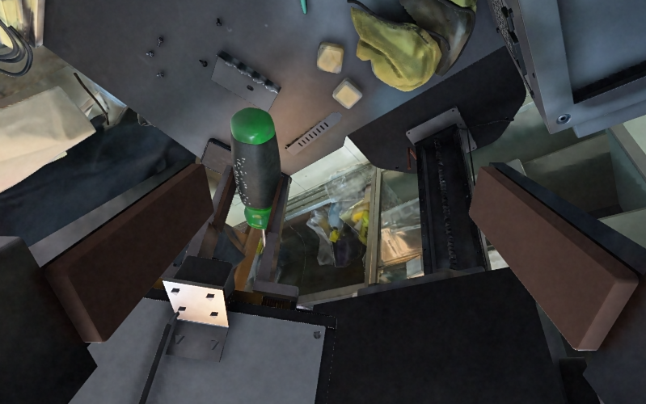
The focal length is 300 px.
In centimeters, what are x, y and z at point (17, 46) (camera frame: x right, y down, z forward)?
(-39.7, -20.1, 42.3)

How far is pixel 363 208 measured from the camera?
1388 millimetres

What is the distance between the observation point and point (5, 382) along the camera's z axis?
0.123ft

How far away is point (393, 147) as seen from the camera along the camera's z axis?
105.5 cm

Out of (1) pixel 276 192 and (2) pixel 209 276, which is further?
(1) pixel 276 192

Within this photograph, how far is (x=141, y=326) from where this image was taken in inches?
6.25

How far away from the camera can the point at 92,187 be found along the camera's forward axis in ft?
2.371

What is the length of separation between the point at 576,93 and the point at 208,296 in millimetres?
267

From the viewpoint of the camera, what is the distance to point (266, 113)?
18.9cm

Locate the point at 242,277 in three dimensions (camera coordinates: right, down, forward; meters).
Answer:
(-0.290, 0.279, 1.093)

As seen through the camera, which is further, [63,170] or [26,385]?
[63,170]

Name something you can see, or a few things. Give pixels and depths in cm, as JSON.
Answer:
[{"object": "beige paper bag", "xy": [4, 149], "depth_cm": 49.9}, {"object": "crumpled yellow fabric", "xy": [410, 47], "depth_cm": 33.4}, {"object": "coiled black cable", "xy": [20, 44], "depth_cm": 41.8}, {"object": "yellowish rounded block", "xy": [327, 54], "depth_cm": 39.3}]

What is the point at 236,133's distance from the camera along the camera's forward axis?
18.1cm

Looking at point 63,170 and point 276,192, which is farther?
point 63,170

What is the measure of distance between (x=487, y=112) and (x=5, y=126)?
108.0 cm

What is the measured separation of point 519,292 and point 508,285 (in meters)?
0.013

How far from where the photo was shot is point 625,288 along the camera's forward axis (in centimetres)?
3.8

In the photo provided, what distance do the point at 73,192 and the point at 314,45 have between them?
66.0 centimetres
